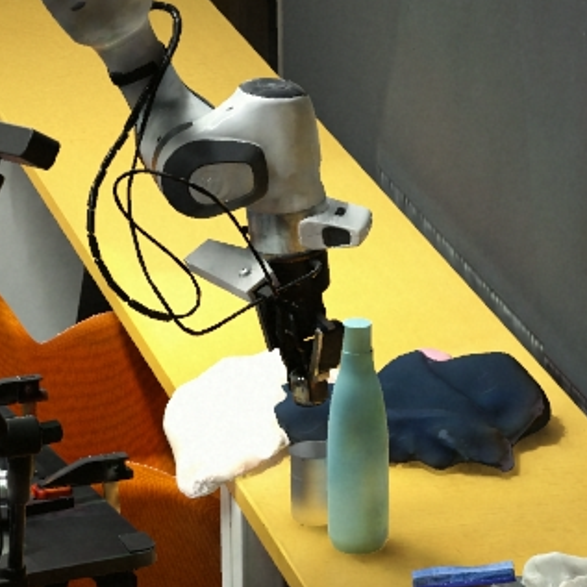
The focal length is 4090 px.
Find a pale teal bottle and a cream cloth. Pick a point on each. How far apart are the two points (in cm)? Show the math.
Pale teal bottle: pixel (347, 491), depth ≈ 450.0 cm
Cream cloth: pixel (219, 434), depth ≈ 485.6 cm
Offset in the image plane ≈ 15.7 cm
Depth offset = 485.6 - 450.0 = 35.6 cm
Total distance = √(offset in the image plane² + depth offset²) = √(15.7² + 35.6²) = 38.9 cm
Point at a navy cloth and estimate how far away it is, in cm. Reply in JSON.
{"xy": [502, 399], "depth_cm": 484.3}
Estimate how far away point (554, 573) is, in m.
4.350
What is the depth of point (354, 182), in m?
5.838
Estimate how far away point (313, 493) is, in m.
4.591
